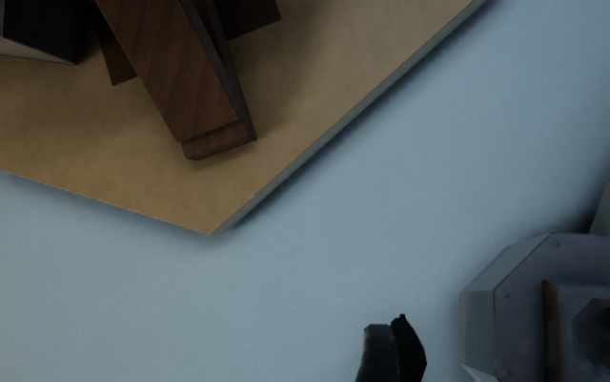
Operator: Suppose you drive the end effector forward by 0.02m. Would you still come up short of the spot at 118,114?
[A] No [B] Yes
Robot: [B]
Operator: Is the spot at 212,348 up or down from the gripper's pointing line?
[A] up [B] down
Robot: [B]
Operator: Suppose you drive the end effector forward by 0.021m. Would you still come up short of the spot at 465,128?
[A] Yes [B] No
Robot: [A]
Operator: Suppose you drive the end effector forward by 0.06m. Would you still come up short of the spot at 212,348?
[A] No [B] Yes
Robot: [A]
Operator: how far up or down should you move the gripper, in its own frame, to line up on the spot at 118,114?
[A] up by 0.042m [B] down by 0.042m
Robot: [A]
